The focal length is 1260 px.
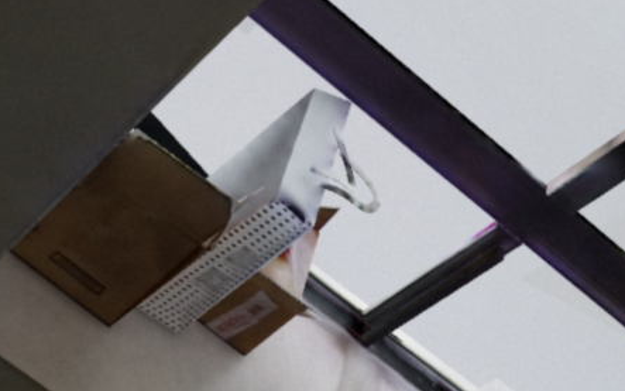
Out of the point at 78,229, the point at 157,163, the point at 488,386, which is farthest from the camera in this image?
the point at 488,386

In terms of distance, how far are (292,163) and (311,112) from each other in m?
0.140

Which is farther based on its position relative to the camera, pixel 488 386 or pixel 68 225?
pixel 488 386

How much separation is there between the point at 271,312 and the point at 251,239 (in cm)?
24.0

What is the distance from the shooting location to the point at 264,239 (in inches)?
80.28

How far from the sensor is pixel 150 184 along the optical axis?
75.35 inches

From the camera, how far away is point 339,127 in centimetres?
216.8

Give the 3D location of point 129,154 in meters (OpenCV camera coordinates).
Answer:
(-0.274, -0.061, 1.880)

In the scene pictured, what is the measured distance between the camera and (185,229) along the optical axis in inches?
77.41

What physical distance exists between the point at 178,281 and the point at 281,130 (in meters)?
0.314

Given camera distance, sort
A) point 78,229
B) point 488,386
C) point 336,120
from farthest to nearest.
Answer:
point 488,386 > point 336,120 > point 78,229

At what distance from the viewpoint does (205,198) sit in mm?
1911

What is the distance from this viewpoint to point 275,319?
224.7 centimetres

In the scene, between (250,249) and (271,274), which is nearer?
(250,249)

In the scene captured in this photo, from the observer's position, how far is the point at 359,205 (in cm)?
206.4

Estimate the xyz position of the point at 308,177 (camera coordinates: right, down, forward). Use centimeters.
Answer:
(-0.7, -3.0, 205.6)

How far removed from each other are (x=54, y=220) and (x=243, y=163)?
1.248 ft

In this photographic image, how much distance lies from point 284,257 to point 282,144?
25.6 cm

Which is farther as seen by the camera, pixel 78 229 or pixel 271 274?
pixel 271 274

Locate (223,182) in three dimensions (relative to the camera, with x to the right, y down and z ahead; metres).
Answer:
(-0.159, -0.023, 2.254)

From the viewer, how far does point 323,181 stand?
2.075 m

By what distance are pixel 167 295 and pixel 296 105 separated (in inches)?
15.79

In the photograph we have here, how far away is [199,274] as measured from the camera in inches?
83.67
